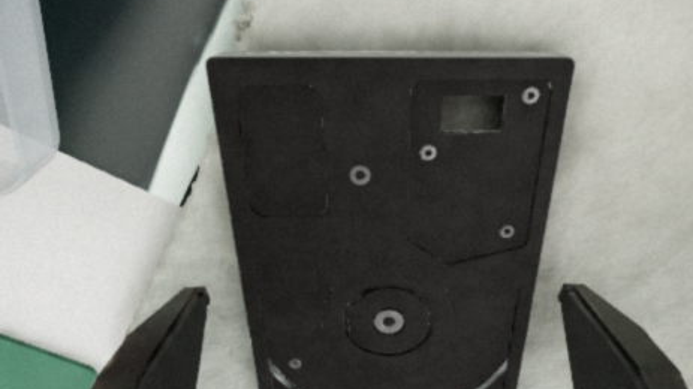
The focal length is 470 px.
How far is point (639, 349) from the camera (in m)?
0.084
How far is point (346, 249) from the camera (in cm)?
10.5
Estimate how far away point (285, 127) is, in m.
0.093
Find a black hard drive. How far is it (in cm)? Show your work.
Pixel: (386, 329)
Edge pixels: (233, 237), (544, 237)
Size in pixels = 544 - 233 = 311 px
Real size ≈ 6.9 cm
Distance = focal length · real size / size in pixels = 470 · 6.9 / 311 = 10.4 cm
